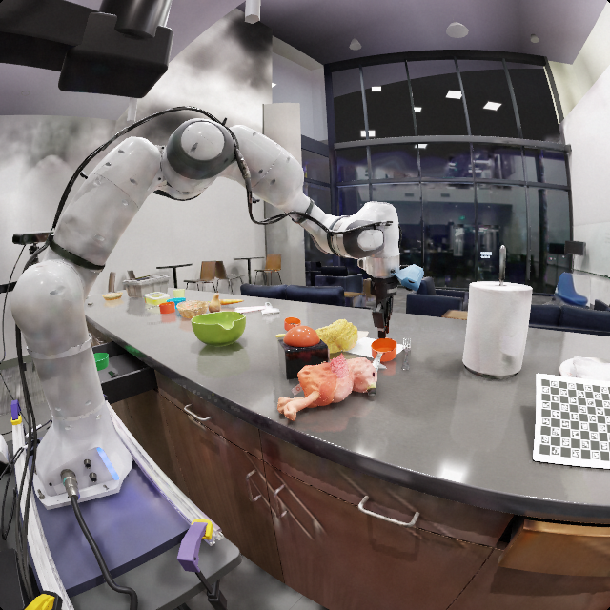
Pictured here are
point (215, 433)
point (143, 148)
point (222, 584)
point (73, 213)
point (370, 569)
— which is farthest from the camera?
point (222, 584)

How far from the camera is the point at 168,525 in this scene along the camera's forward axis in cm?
32.2

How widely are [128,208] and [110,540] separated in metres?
0.508

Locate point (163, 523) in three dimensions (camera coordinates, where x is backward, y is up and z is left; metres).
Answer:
(-0.324, -0.330, 0.213)

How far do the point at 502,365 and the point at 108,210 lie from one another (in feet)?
2.757

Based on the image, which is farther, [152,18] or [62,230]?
[62,230]

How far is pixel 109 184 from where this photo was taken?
348 millimetres

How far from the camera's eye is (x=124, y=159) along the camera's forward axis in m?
0.357

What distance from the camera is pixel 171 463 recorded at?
1.036 meters

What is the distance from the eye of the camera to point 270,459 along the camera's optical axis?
1.922 ft

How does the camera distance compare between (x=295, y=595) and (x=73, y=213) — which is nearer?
(x=73, y=213)

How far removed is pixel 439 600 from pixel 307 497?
1.380 ft

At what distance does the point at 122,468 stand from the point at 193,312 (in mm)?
957

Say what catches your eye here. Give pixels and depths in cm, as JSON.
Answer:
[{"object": "white paper towel roll", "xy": [499, 315], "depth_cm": 57.0}, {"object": "brown cabinet door", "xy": [214, 469], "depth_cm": 77.3}, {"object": "orange-red measuring cup", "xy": [382, 354], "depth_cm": 75.0}]

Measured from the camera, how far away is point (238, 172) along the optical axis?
49.4cm

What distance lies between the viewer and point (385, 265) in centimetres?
68.9

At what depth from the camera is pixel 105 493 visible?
1.139 feet

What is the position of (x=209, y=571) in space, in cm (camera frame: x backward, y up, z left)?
(-26.9, -35.9, 12.9)
